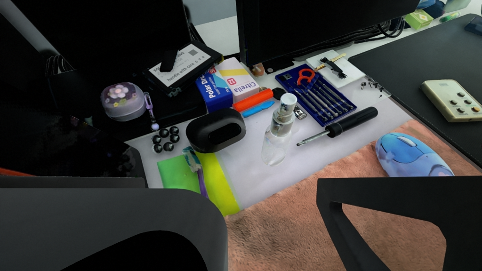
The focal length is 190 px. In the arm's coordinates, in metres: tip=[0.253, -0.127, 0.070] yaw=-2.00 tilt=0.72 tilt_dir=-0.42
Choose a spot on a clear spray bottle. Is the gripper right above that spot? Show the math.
Clear spray bottle: pixel (273, 147)
Spot straight below the gripper: (236, 224)
Gap right in the picture ≈ 0.040 m
Gap up in the picture ≈ 0.070 m
Picture right, in the arm's axes = (cos(yaw), sin(yaw)) = (cos(-2.00), sin(-2.00)) = (-0.416, -0.909)
Picture up, in the arm's axes = (-sin(yaw), cos(yaw)) = (0.909, -0.416)
Move = gap right × picture right + gap up × picture up = 0.040 × (-0.416, -0.909) + 0.070 × (0.909, -0.416) = (0.047, -0.065) m
Goal = tip + move = (0.253, -0.127) + (0.047, -0.065) = (0.300, -0.192) m
Distance to move = √(0.047² + (-0.065)²) = 0.080 m
Lined up (within 0.02 m)? 0.080 ≥ 0.02, so no
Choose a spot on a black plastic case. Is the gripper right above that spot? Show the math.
Black plastic case: pixel (202, 131)
Spot straight below the gripper: (236, 224)
Gap right in the picture ≈ -0.043 m
Gap up in the picture ≈ 0.101 m
Picture right, in the arm's axes = (cos(yaw), sin(yaw)) = (cos(-2.00), sin(-2.00)) = (-0.416, -0.909)
Picture up, in the arm's axes = (-sin(yaw), cos(yaw)) = (0.909, -0.416)
Move = gap right × picture right + gap up × picture up = -0.043 × (-0.416, -0.909) + 0.101 × (0.909, -0.416) = (0.110, -0.003) m
Goal = tip + move = (0.253, -0.127) + (0.110, -0.003) = (0.363, -0.130) m
Distance to move = √(0.110² + (-0.003)²) = 0.110 m
Lined up (within 0.02 m)? 0.110 ≥ 0.02, so no
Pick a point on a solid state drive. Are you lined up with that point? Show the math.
Solid state drive: pixel (195, 56)
Spot straight below the gripper: (236, 224)
Gap right in the picture ≈ -0.066 m
Gap up in the picture ≈ 0.234 m
Picture right, in the arm's axes = (cos(yaw), sin(yaw)) = (cos(-2.00), sin(-2.00)) = (-0.416, -0.909)
Picture up, in the arm's axes = (-sin(yaw), cos(yaw)) = (0.909, -0.416)
Move = gap right × picture right + gap up × picture up = -0.066 × (-0.416, -0.909) + 0.234 × (0.909, -0.416) = (0.240, -0.037) m
Goal = tip + move = (0.253, -0.127) + (0.240, -0.037) = (0.493, -0.164) m
Distance to move = √(0.240² + (-0.037)²) = 0.243 m
Lined up (within 0.02 m)? 0.243 ≥ 0.02, so no
